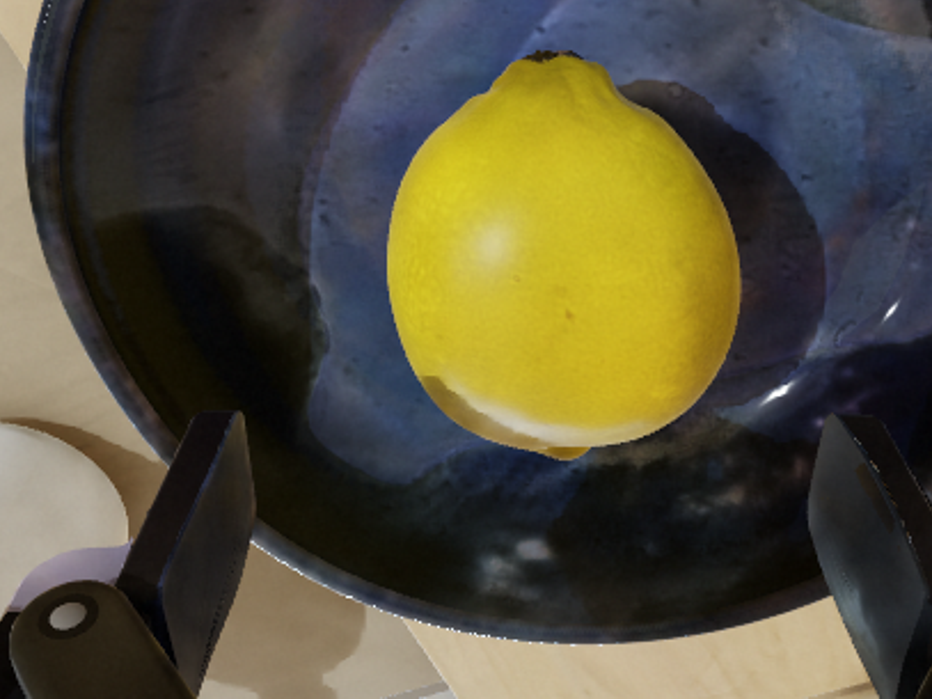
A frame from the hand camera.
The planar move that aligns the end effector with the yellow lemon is 0.009 metres to the right and 0.030 metres up.
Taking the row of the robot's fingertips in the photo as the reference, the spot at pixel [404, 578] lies below it.
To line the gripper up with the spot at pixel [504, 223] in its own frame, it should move 0.004 metres to the left and 0.028 metres up.
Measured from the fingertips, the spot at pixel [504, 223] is 0.031 metres away.
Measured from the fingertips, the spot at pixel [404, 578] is 0.070 metres away.
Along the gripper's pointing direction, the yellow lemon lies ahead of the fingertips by 0.014 metres.
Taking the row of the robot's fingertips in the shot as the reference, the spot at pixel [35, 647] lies below it.
